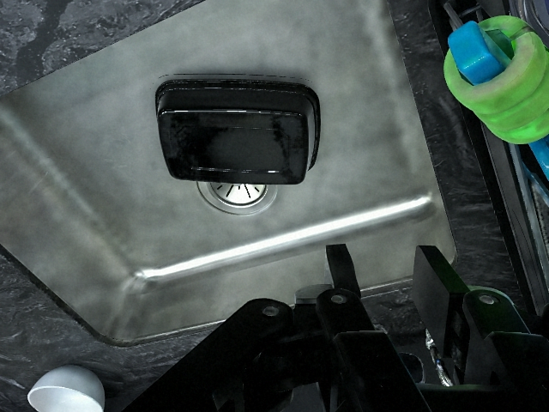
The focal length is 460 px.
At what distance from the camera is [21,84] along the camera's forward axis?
0.43 meters

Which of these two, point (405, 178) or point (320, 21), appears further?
point (405, 178)

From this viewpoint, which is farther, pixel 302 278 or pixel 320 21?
pixel 302 278

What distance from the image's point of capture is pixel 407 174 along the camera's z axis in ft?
2.10

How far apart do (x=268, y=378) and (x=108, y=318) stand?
26.69 inches

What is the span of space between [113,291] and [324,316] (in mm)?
702

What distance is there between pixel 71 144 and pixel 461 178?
1.671 ft

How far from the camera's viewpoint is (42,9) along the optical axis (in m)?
0.39

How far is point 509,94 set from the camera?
176 millimetres

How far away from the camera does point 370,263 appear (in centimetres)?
63.5

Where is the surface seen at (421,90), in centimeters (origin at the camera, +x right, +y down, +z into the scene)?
(12.9, -10.1, 40.8)

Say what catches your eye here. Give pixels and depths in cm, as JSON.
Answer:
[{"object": "black container", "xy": [263, 131], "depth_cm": 56.2}]

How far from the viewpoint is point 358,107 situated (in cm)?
58.0

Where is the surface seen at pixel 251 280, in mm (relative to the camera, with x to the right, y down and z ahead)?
(-35, 113, 708)

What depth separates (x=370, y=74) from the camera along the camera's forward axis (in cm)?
55.1

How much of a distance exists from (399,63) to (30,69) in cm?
38.1

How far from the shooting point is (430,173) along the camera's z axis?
0.62m

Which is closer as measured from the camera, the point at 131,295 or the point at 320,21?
the point at 320,21
